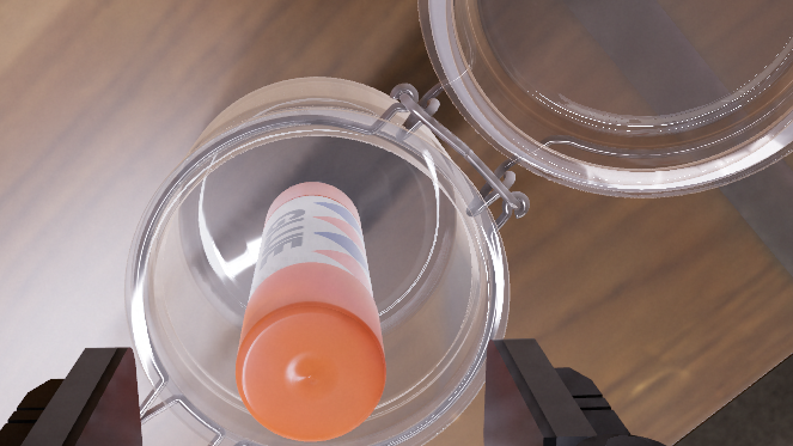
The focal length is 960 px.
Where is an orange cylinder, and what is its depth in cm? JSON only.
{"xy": [315, 366], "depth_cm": 16.8}
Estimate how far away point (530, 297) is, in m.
0.280
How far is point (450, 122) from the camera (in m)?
0.263
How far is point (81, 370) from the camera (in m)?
0.138
